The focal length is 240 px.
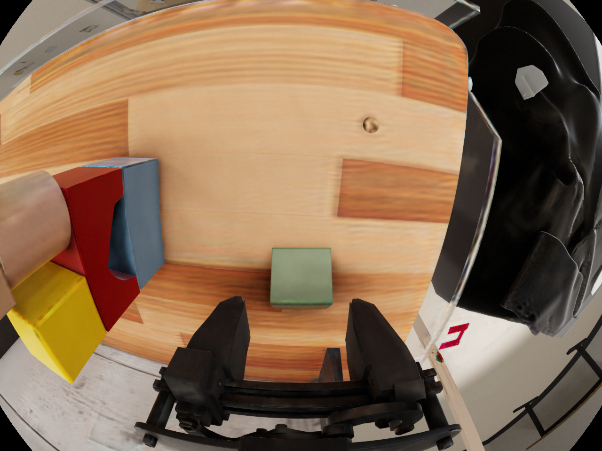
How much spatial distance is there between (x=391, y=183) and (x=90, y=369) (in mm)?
277

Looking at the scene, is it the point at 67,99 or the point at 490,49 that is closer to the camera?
the point at 67,99

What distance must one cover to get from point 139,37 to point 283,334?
193 millimetres

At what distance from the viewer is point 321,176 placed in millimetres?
107

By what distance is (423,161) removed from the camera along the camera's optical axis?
0.341ft

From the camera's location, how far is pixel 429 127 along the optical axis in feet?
0.320

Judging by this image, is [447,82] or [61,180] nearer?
[61,180]

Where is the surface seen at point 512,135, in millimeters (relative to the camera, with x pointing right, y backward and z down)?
(213, -165, -91)

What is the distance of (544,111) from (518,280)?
15.0cm

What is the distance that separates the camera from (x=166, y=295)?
0.133 m

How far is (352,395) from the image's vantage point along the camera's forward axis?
6.5 centimetres

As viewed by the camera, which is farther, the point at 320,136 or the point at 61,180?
the point at 320,136

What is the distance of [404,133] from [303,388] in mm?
111

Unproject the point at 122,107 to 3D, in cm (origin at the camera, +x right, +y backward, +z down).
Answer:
(-9.3, -9.1, -6.2)

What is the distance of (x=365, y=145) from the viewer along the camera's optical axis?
10.2 centimetres

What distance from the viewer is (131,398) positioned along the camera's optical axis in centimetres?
12.3

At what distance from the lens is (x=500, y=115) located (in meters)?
0.176
